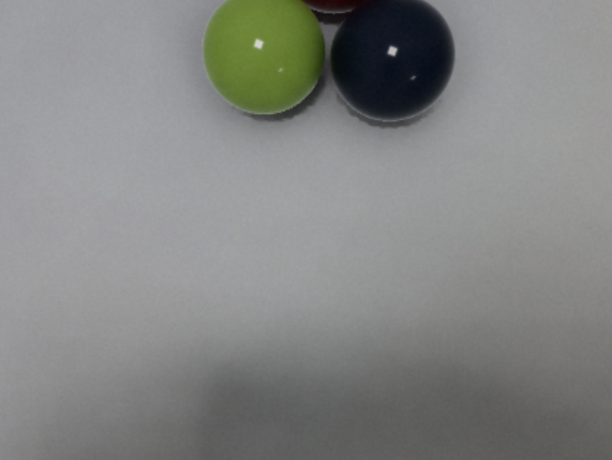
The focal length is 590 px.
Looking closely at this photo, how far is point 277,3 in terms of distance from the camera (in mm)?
156

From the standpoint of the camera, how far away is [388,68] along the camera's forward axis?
156 mm

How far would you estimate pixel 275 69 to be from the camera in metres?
0.16

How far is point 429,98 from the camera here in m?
0.17
